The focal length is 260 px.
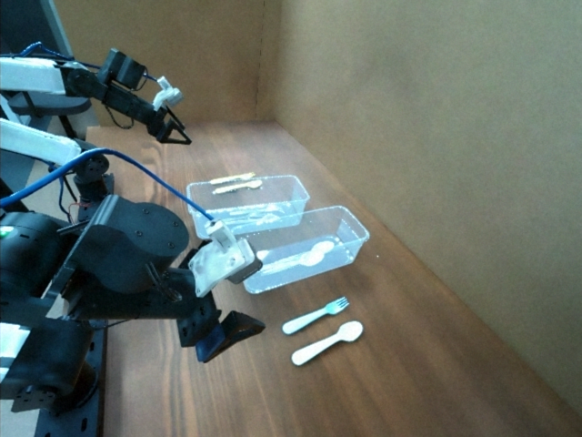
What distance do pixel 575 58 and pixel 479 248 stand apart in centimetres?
35.4

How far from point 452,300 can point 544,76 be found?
47.5cm

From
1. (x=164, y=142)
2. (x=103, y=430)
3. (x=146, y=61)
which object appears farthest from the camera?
(x=146, y=61)

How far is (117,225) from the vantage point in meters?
0.189

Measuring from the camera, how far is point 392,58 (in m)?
0.665

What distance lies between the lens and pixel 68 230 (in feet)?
0.758

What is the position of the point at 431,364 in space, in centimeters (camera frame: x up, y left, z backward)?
(-28.5, -27.4, -49.7)

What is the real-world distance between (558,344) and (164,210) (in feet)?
2.267

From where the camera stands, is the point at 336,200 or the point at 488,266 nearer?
the point at 488,266

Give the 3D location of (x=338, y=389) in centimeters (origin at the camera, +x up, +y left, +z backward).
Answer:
(-29.9, -8.4, -44.7)

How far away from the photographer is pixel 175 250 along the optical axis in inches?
8.30

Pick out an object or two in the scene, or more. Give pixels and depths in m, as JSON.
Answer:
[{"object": "light blue fork", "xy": [294, 325], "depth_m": 0.516}, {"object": "white spoon", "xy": [351, 330], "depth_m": 0.527}]

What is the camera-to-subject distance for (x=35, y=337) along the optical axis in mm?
289

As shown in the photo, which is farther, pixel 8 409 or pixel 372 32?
pixel 8 409

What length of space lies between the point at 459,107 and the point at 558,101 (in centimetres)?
15.9

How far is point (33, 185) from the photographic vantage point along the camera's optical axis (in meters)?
0.199

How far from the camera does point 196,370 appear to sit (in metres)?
0.443

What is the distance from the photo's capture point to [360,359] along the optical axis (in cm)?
49.0
